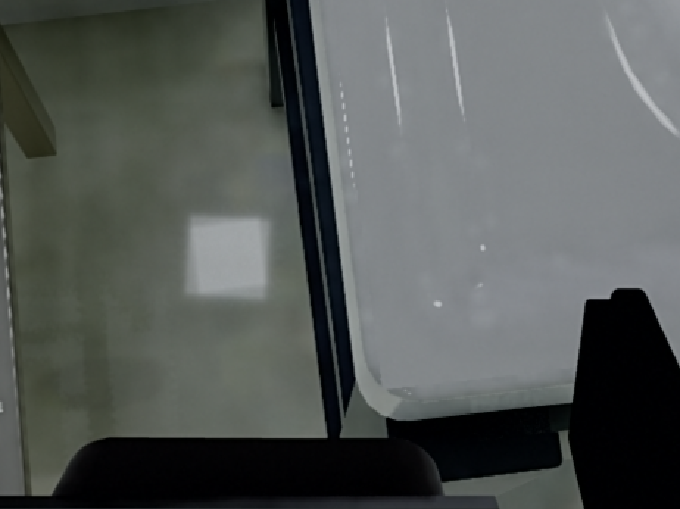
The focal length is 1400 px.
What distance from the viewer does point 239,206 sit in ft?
3.644

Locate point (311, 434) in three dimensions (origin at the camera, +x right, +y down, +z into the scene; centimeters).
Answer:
(-2.2, 13.7, 107.1)

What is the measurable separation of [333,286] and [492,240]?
341mm

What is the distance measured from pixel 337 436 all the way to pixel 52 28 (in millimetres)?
462

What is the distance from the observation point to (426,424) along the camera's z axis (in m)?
0.334

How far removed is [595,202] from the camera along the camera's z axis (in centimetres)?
31.3

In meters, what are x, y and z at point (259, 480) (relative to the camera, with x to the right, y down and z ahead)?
(-0.005, 0.013, 0.082)

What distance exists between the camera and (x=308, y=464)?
0.277ft

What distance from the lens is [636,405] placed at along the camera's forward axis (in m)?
0.151

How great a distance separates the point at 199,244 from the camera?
1.103 metres

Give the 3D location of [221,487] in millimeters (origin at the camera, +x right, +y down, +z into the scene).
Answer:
(-7, 13, 80)

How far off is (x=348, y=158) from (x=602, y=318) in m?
0.150

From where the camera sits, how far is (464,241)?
1.012ft

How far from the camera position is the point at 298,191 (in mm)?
913

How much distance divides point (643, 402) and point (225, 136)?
987 millimetres

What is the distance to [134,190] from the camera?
1.111 m
